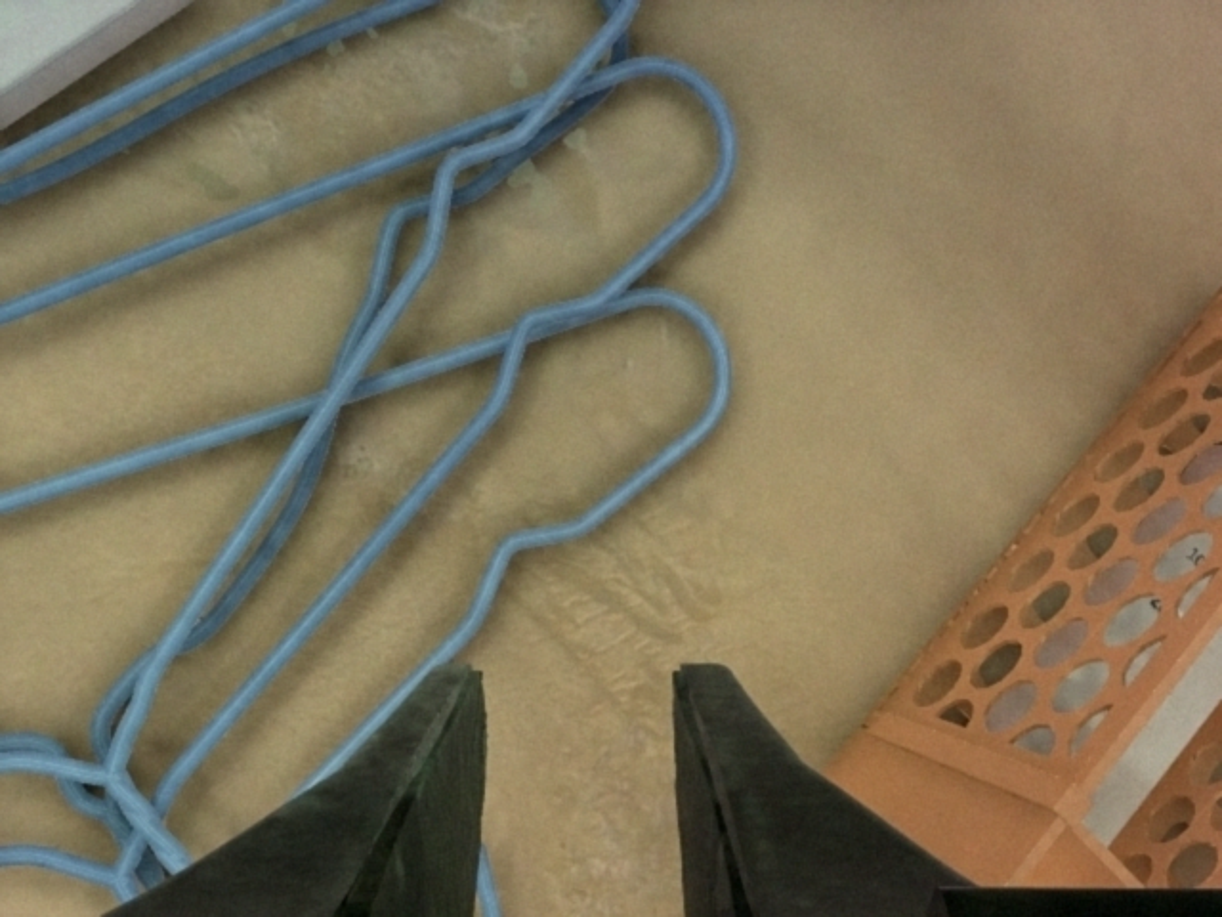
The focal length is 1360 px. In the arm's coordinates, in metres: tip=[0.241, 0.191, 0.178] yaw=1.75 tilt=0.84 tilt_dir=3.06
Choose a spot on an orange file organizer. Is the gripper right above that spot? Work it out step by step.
Orange file organizer: at (1009, 810)
Spot straight below the gripper: (377, 545)
Gap right in the picture ≈ 0.126 m
Gap up in the picture ≈ -0.056 m
Picture right, in the arm's axes = (cos(yaw), sin(yaw)) = (cos(1.75), sin(1.75)) = (-0.178, 0.984)
Picture up, in the arm's axes = (-sin(yaw), cos(yaw)) = (-0.984, -0.178)
Move = gap right × picture right + gap up × picture up = 0.126 × (-0.178, 0.984) + (-0.056) × (-0.984, -0.178) = (0.033, 0.134) m
New position = tip + move = (0.241, 0.191) + (0.033, 0.134) = (0.274, 0.325) m
Length of the move = √(0.033² + 0.134²) = 0.138 m
Lined up (within 0.02 m)? 0.138 ≥ 0.02, so no
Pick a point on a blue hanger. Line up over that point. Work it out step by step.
Blue hanger: at (46, 763)
Spot straight below the gripper: (377, 545)
Gap right in the picture ≈ -0.070 m
Gap up in the picture ≈ -0.044 m
Picture right, in the arm's axes = (cos(yaw), sin(yaw)) = (cos(1.75), sin(1.75)) = (-0.178, 0.984)
Picture up, in the arm's axes = (-sin(yaw), cos(yaw)) = (-0.984, -0.178)
Move = gap right × picture right + gap up × picture up = -0.070 × (-0.178, 0.984) + (-0.044) × (-0.984, -0.178) = (0.056, -0.061) m
New position = tip + move = (0.241, 0.191) + (0.056, -0.061) = (0.297, 0.130) m
Length of the move = √(0.056² + (-0.061)²) = 0.083 m
Lined up before the move (within 0.02 m)? 0.083 ≥ 0.02, so no
